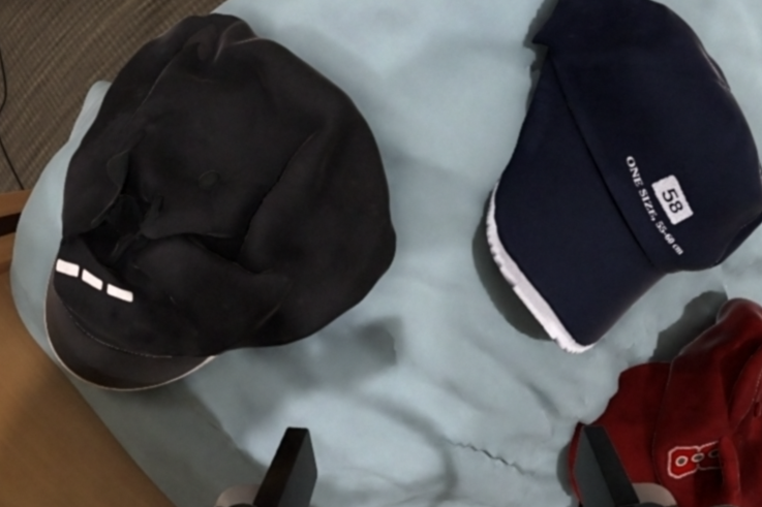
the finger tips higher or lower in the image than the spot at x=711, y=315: lower
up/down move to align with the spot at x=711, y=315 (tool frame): down: 4 centimetres
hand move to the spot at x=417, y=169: left: 2 centimetres, up: 8 centimetres, forward: 14 centimetres
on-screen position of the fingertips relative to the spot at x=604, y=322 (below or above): below
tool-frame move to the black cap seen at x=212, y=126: left: 11 centimetres, up: 11 centimetres, forward: 8 centimetres
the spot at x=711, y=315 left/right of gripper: right
